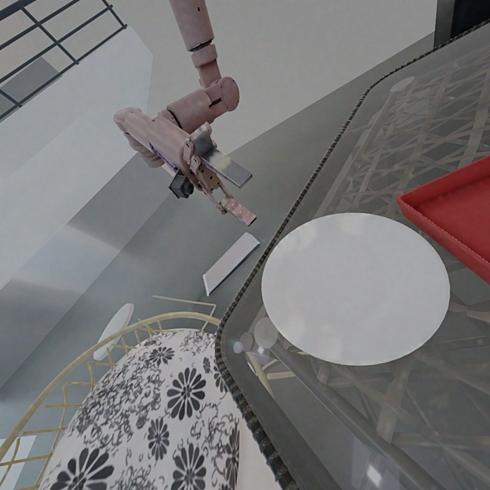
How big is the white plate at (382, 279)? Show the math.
True size ≈ 14.3 cm
Edge pixels: (355, 213), (355, 365)
Apparent size = 365 − 213 = 152 px
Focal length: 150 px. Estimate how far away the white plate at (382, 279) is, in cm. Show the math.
Depth = focal length × true size / apparent size = 150 × 14.3 / 152 = 14.1 cm
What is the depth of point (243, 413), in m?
0.142
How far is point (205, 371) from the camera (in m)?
0.390
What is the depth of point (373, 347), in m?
0.107
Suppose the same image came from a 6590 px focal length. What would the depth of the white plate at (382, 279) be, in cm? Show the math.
Depth = focal length × true size / apparent size = 6590 × 14.3 / 152 = 620.0 cm
